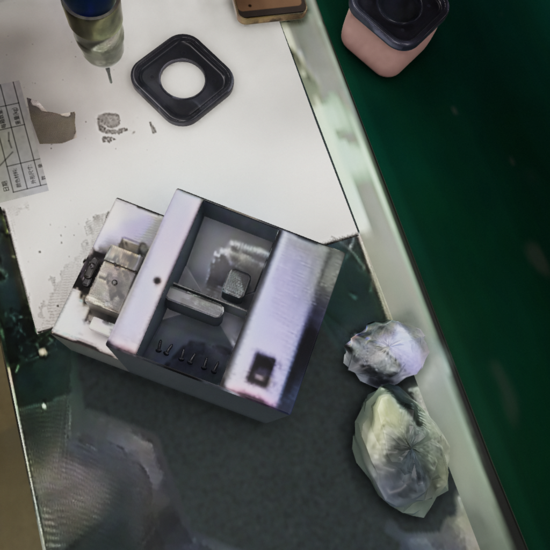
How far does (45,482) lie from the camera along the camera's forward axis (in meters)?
0.505

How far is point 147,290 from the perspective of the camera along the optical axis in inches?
16.18

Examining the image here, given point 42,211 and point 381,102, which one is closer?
point 42,211

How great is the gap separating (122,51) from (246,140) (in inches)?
7.33

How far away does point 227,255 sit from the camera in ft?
1.544

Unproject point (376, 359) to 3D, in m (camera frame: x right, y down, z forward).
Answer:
(0.093, 0.078, 0.547)

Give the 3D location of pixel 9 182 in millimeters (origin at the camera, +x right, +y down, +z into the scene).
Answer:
(-256, -90, 573)

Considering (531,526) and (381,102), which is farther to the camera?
(381,102)

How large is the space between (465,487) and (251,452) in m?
0.202

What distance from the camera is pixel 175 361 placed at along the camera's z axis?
1.432 ft

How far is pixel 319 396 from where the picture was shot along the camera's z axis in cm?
55.3

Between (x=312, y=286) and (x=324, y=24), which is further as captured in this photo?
(x=324, y=24)

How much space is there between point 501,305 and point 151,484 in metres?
0.383

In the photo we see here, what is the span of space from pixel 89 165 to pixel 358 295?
11.66 inches

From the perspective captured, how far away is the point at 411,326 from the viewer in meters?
0.570

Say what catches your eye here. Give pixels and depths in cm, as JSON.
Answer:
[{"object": "machine", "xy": [268, 298], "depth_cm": 42.0}, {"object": "crumpled plastic bag", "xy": [405, 451], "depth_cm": 50.5}]

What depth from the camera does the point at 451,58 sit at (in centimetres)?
68.7

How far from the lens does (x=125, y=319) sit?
403 mm
